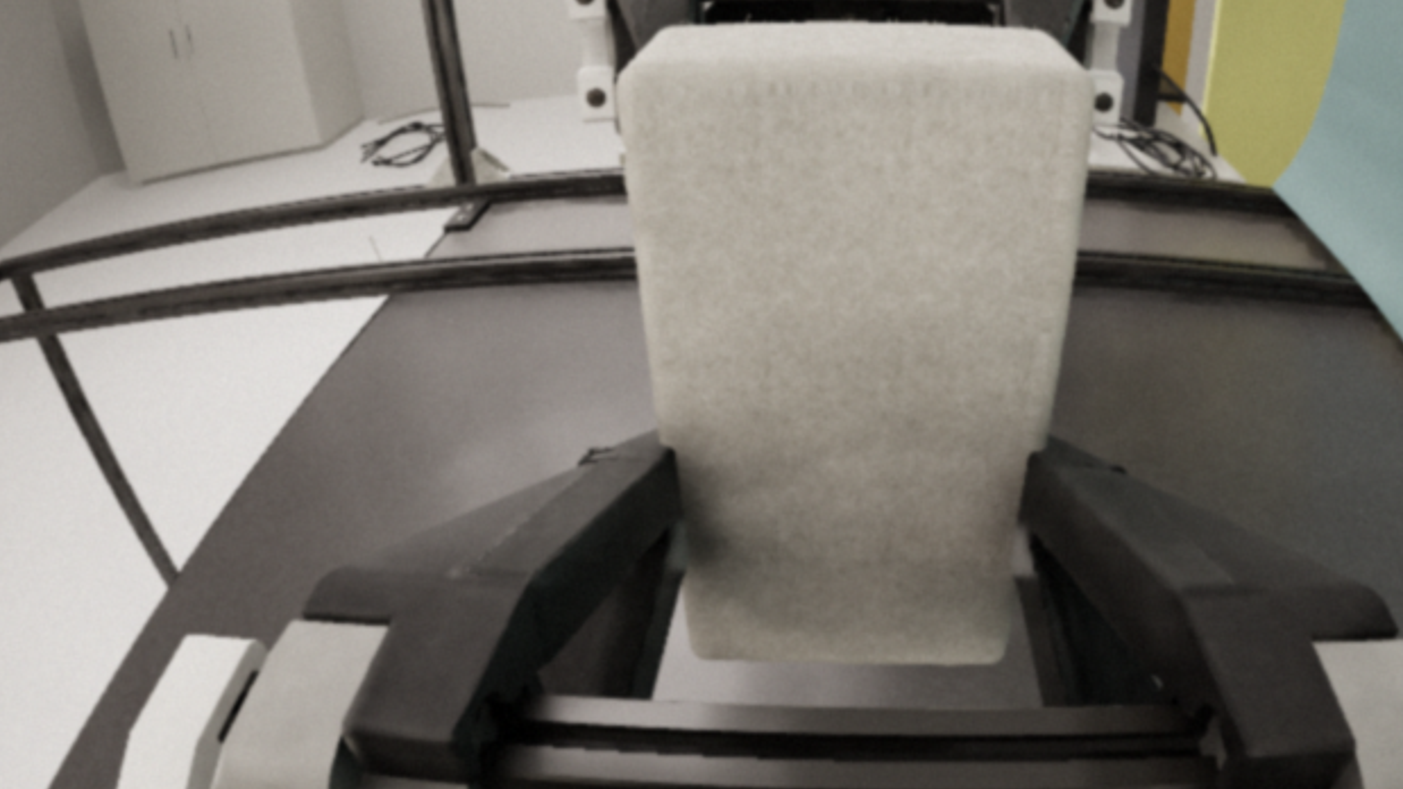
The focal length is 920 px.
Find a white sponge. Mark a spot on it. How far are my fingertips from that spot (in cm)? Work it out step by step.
Where the fingertips would meet: at (851, 428), depth ≈ 15.6 cm
White sponge: at (830, 327), depth ≈ 12.0 cm
Ahead = object depth - fingertip depth = 12.0 - 15.6 = -3.6 cm
Right of the fingertips ≈ -0.5 cm
Down from the fingertips ≈ -1.0 cm
Straight-line distance = sqrt(ahead^2 + right^2 + down^2) = sqrt((-3.6)^2 + (-0.5)^2 + (-1.0)^2) = 3.8 cm
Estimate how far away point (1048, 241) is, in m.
0.109
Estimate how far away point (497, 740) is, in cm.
8.6
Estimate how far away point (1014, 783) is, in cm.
7.7
